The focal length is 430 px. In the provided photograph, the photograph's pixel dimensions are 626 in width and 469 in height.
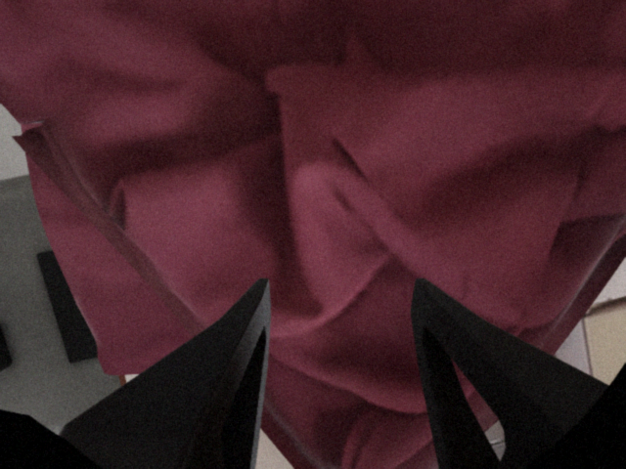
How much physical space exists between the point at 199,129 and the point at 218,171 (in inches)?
0.61

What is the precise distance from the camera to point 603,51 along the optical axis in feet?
0.51

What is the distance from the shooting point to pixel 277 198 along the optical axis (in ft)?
0.50

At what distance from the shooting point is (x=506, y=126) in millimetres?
154

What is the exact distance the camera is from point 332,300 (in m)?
0.16

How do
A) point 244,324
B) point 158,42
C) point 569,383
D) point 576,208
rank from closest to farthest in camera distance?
point 569,383
point 244,324
point 158,42
point 576,208

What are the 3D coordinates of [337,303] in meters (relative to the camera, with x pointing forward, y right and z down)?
(0.156, 0.009, 0.025)

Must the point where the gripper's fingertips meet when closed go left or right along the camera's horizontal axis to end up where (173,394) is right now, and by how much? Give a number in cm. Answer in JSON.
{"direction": "left", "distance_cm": 3.1}

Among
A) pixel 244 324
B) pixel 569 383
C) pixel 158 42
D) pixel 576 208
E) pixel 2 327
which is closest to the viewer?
pixel 569 383

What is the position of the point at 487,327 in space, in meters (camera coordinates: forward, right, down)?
(0.094, 0.038, 0.020)

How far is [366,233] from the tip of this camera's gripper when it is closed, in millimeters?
28

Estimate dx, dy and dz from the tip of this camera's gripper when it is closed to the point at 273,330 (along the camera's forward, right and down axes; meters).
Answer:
(0.028, -0.024, 0.018)

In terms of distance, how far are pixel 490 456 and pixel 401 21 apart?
13.9 cm

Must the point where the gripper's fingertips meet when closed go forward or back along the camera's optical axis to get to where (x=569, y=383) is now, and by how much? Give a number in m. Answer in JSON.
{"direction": "back", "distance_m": 0.063}

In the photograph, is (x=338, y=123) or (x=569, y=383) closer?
(x=569, y=383)

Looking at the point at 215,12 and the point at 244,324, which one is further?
the point at 215,12

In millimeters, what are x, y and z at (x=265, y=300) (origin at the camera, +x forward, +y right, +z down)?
(122, -13, 18)

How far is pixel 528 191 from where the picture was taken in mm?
159

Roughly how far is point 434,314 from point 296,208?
62mm

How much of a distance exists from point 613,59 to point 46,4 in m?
0.19

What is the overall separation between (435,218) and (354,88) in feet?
0.18

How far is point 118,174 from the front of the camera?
15.9cm

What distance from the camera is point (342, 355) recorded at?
161mm

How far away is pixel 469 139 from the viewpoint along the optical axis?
0.15 metres

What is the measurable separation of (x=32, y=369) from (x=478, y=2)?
0.87m

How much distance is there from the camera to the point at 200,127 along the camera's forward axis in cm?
14.7
